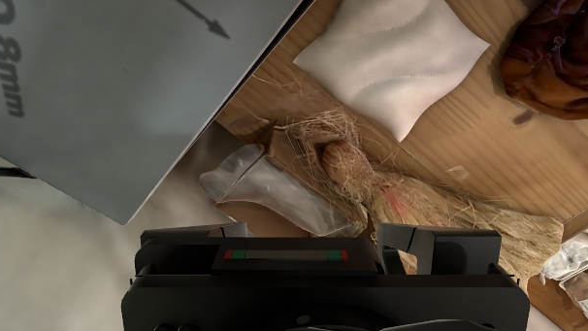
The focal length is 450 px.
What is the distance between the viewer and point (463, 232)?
0.448 feet

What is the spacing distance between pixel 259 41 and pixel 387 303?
17.4 cm

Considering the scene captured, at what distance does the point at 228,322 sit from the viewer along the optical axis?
0.370 feet

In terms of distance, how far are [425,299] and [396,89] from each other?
0.370 meters

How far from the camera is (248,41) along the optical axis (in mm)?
247

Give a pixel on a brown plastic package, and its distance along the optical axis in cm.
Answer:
(586, 288), 89.0 cm

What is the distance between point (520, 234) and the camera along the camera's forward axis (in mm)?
503

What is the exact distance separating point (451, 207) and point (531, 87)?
147 mm

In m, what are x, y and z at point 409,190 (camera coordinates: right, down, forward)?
(0.127, 0.028, 0.491)

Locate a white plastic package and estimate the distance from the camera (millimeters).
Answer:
(584, 240), 790 millimeters

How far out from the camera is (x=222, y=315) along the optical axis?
112 mm

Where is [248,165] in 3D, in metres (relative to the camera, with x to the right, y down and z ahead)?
(-0.045, 0.000, 0.457)

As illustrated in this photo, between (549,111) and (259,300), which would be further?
(549,111)

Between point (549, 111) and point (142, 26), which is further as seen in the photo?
point (549, 111)

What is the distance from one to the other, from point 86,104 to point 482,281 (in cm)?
25.0

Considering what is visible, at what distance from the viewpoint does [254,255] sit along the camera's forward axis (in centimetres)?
12.1

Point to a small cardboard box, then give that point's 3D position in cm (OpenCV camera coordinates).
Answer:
(298, 150), at (0.5, -1.5, 47.8)

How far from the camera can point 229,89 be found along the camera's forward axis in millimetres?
264

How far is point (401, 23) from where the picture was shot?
42.4cm

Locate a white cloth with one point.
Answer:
(383, 13)

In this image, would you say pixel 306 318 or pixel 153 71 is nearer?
pixel 306 318
